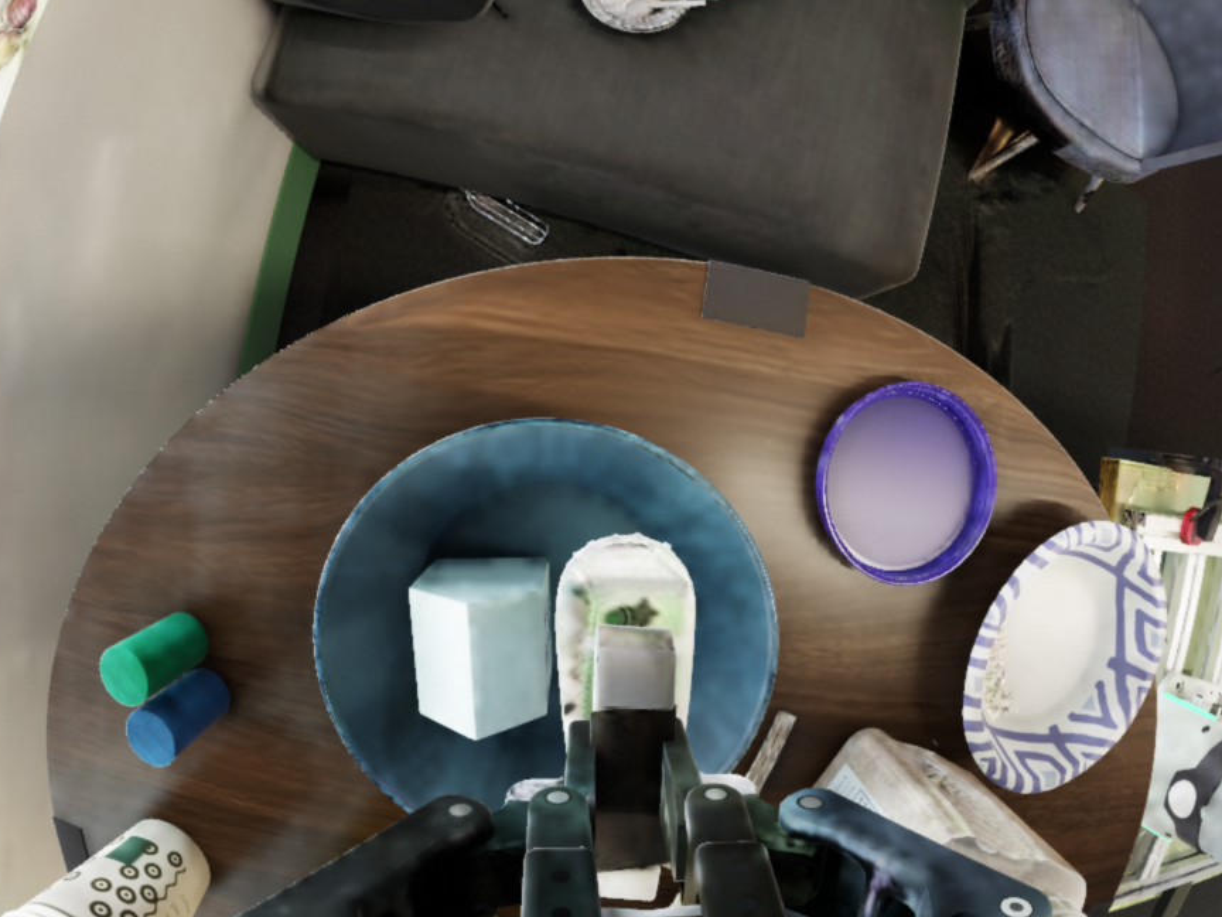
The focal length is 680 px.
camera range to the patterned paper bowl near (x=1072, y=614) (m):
0.311
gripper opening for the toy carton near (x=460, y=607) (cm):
5.4
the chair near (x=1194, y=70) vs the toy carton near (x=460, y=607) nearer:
toy carton
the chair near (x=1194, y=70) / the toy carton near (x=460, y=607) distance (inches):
67.5
